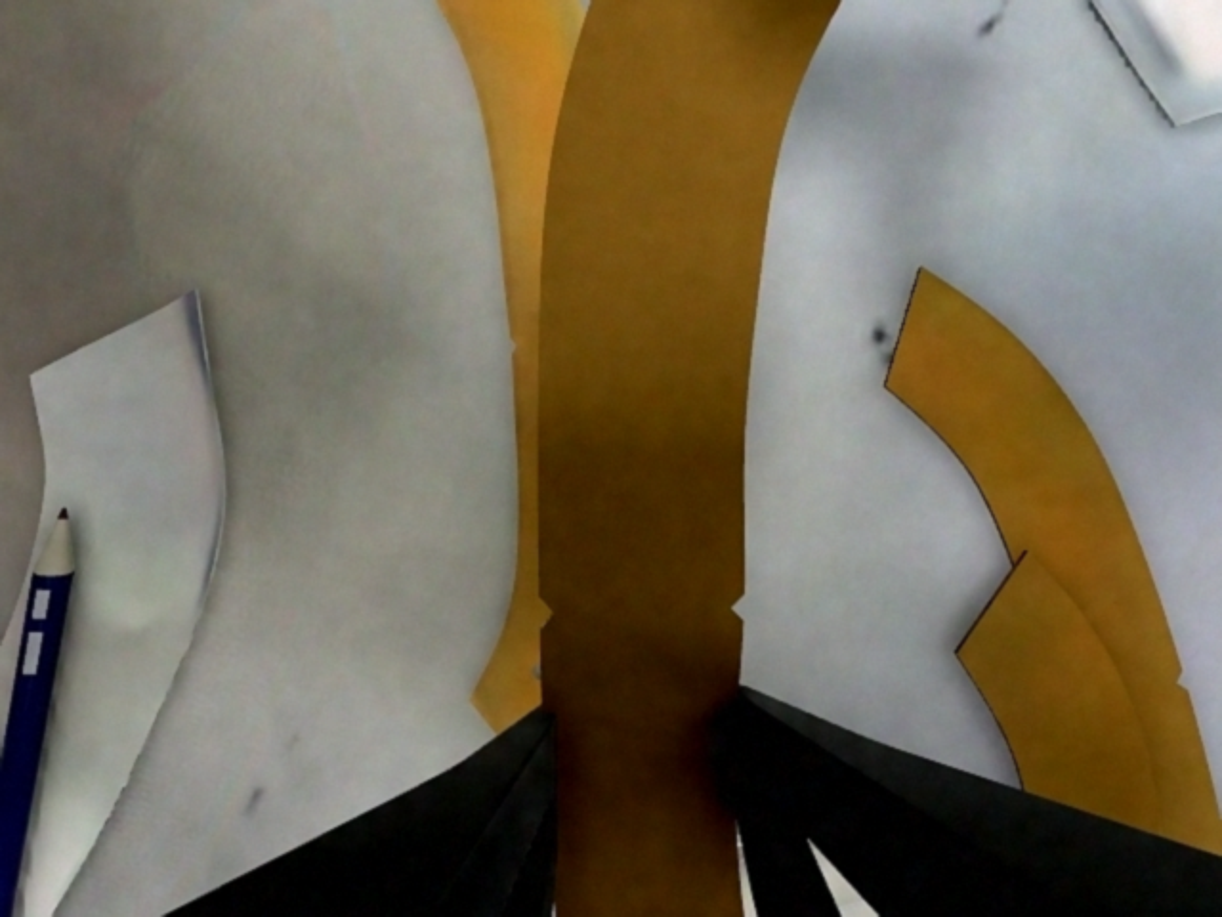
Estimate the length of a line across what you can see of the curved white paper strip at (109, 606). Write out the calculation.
True span ~ 15.8 cm
Edges: (82, 865), (140, 319)
Apparent span = sqrt((140 - 82)**2 + (865 - 319)**2) = 549 px
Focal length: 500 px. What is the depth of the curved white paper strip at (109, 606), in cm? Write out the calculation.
Depth = focal length * true span / apparent span = 500 * 15.8 / 549 = 14.4 cm
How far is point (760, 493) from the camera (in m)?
0.126
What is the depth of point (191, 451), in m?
0.134
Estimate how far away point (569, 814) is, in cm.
7.5
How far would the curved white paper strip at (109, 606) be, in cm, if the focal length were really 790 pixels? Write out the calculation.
Depth = focal length * true span / apparent span = 790 * 15.8 / 549 = 22.7 cm
